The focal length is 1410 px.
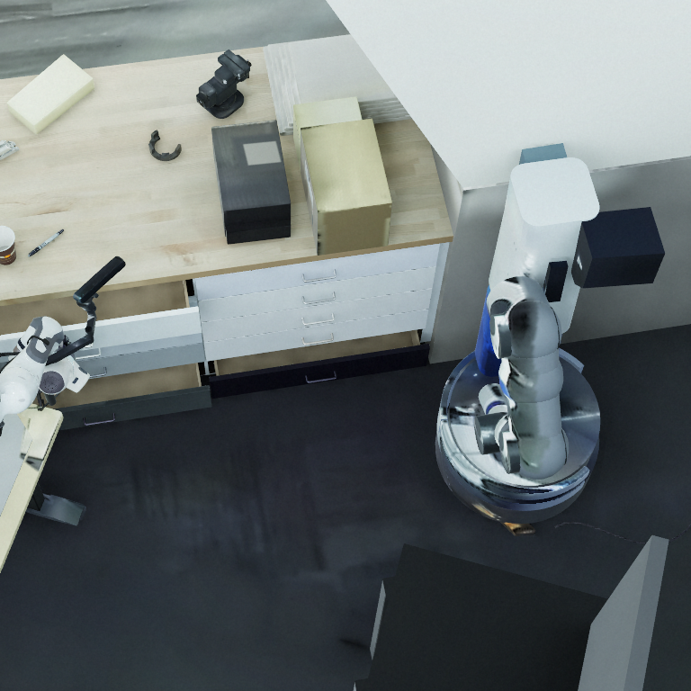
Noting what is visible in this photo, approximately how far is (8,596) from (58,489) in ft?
1.309

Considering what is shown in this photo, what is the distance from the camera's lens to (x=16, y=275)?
13.815ft

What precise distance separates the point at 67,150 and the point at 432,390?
1.549 meters

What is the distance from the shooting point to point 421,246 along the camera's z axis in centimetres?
434.4

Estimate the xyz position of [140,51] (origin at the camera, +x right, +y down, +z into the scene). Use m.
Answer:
(-0.829, -1.189, 5.694)

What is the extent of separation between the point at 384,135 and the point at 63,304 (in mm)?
1144

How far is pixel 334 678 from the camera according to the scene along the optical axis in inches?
179.98

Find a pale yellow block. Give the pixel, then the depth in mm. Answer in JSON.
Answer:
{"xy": [57, 83], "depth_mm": 4470}

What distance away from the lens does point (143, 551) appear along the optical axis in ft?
15.566

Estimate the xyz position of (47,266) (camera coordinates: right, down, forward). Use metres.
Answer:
(-0.897, -0.237, 4.228)

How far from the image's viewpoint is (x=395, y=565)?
4.752 m

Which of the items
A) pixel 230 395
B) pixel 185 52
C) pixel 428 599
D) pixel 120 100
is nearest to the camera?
pixel 428 599

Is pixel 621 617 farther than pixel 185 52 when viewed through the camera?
No

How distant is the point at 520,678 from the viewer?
3.842 meters

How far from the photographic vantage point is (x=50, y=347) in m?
3.813

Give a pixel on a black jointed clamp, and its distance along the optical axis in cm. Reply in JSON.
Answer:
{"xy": [217, 99], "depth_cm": 444.1}

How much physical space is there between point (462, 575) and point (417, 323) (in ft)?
3.682

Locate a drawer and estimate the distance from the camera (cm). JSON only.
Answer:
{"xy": [350, 289], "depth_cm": 451.6}

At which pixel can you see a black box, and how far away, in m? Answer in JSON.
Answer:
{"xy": [242, 157], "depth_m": 4.245}

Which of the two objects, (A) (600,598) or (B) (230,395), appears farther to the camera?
(B) (230,395)

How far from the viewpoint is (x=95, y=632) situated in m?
4.614
